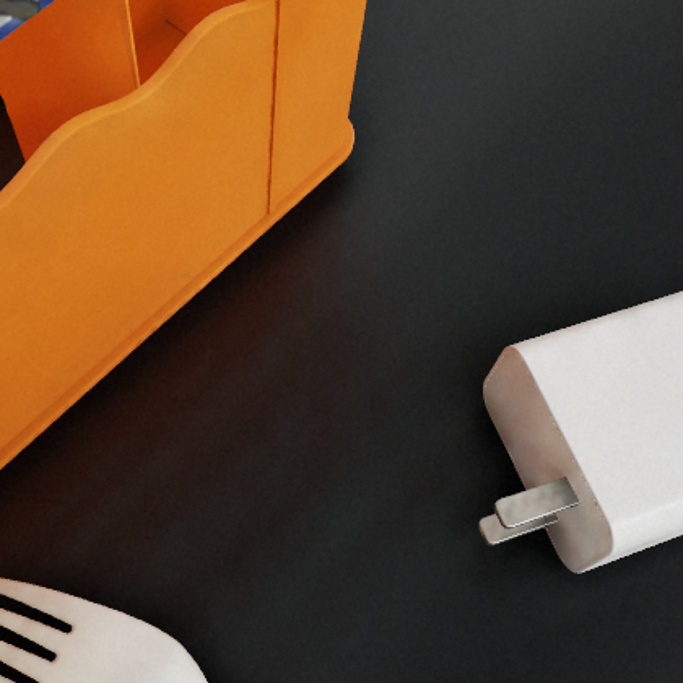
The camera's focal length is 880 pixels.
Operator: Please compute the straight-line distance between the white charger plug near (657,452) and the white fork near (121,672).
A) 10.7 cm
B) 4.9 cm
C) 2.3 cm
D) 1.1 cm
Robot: A)
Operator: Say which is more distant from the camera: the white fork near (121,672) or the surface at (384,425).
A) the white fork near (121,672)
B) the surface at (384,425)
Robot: B)
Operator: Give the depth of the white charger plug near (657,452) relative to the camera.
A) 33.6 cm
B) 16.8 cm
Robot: B)
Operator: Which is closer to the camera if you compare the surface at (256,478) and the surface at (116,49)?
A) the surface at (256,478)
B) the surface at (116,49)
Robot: B)
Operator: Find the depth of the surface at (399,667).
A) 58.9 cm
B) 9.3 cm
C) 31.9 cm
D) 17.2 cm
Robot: D)
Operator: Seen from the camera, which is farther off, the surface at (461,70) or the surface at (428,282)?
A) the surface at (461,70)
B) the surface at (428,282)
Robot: A)
